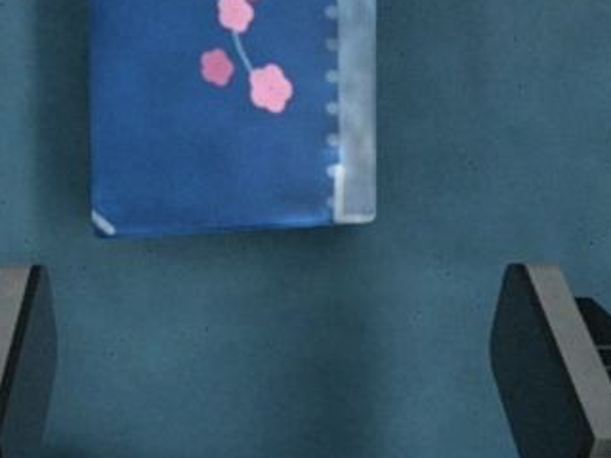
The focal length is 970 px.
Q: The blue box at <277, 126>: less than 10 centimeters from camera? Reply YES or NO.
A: NO.
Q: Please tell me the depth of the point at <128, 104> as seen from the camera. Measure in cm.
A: 16.0 centimeters.
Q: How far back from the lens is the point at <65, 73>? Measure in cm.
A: 19.3 centimeters.
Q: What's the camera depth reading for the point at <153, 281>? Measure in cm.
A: 19.8 centimeters.
